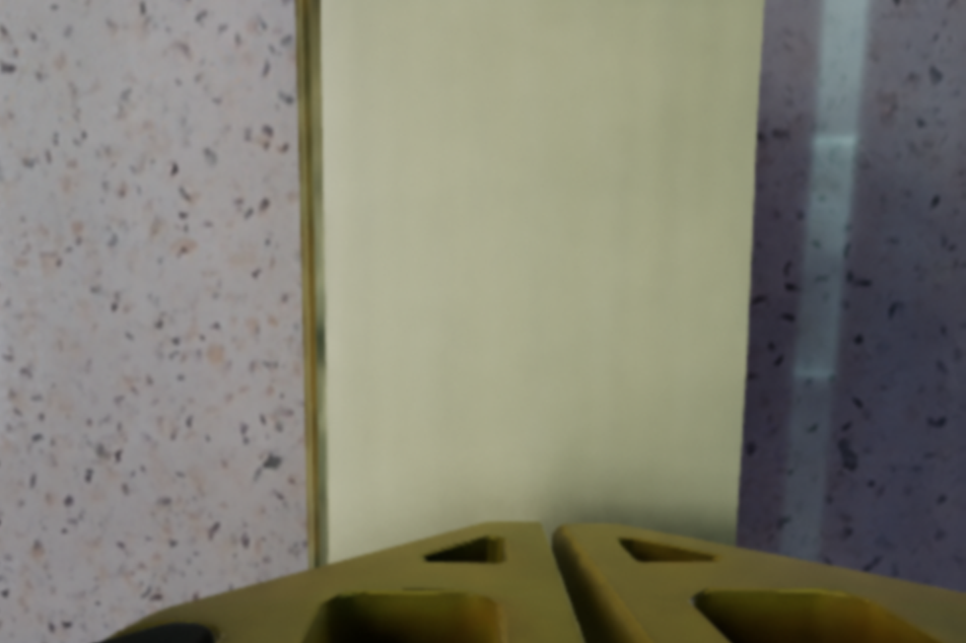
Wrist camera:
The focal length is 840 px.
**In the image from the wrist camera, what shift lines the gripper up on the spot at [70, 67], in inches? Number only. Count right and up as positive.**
[-3.5, 1.3]

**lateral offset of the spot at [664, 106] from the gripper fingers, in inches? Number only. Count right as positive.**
0.4

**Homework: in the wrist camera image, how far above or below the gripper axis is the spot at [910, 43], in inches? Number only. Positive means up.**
1.5

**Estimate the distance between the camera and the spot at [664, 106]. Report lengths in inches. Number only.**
3.0

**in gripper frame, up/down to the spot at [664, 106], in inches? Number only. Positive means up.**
1.5

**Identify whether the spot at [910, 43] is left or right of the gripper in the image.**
right

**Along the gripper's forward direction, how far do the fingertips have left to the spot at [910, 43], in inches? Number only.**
5.0

